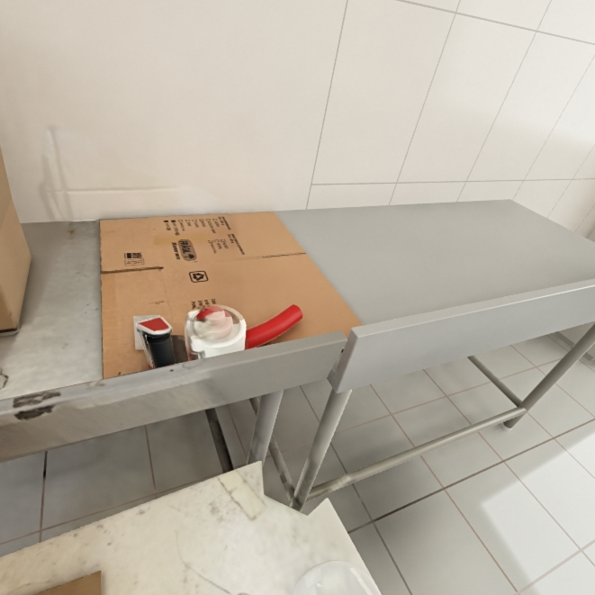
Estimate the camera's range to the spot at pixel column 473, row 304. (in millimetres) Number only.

656

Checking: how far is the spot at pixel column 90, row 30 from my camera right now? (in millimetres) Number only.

654

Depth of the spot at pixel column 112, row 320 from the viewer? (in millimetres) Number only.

602

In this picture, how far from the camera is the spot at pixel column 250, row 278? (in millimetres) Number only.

765

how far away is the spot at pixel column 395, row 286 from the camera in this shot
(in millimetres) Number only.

853

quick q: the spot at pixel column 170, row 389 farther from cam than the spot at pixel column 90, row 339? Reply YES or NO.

NO

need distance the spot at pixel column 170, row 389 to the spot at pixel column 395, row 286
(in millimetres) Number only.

585

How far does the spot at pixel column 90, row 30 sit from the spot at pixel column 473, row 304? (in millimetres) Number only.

875

